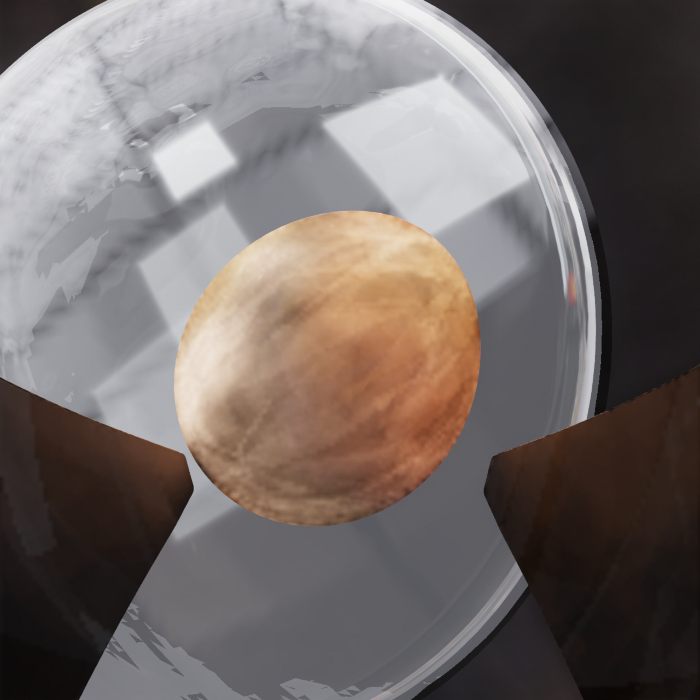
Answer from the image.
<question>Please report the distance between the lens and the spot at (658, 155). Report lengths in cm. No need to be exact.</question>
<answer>7</answer>
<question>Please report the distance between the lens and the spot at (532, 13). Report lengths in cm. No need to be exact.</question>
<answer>9</answer>
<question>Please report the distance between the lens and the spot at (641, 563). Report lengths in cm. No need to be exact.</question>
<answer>3</answer>
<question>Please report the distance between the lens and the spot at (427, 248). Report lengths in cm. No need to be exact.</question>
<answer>9</answer>
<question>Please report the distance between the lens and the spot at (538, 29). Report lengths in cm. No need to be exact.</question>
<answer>9</answer>
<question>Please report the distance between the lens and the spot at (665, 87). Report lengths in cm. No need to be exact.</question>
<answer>6</answer>
